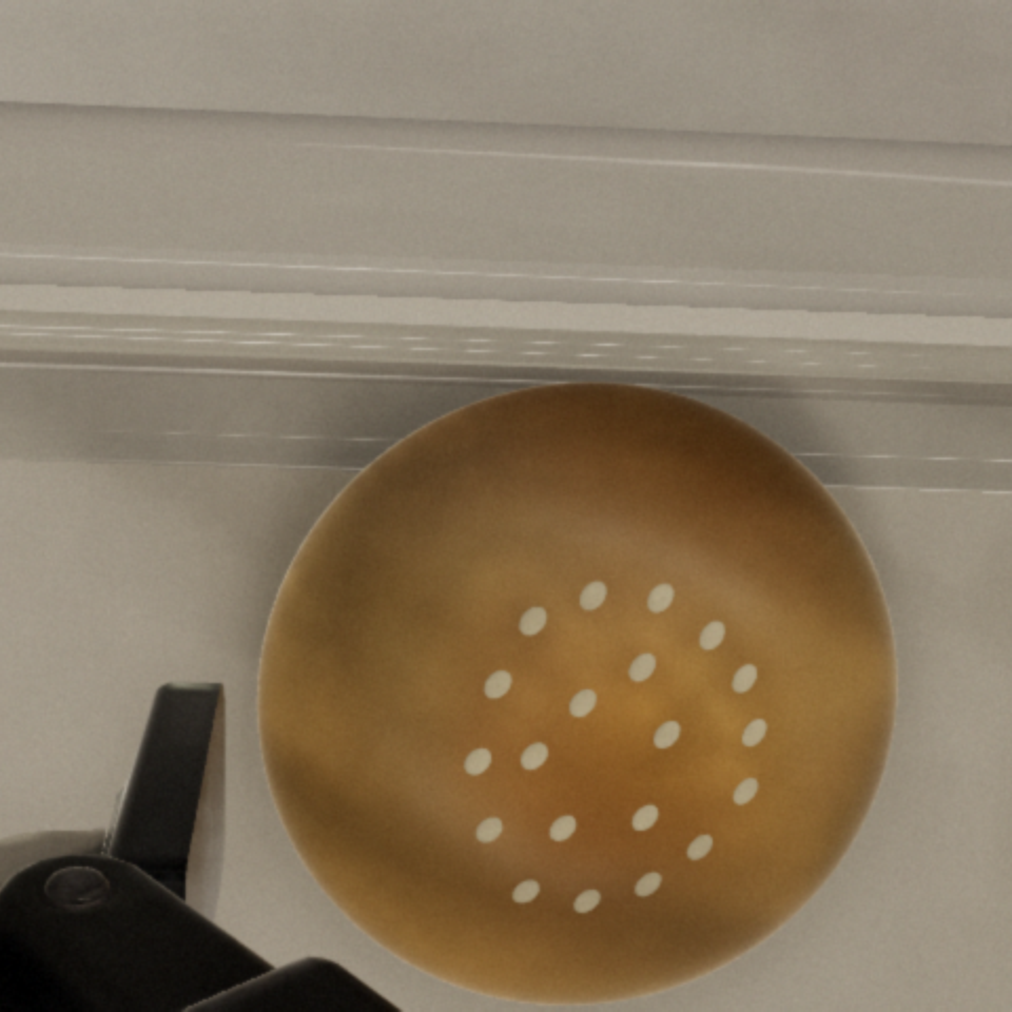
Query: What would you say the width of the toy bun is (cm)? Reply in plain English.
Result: 6.9 cm wide.
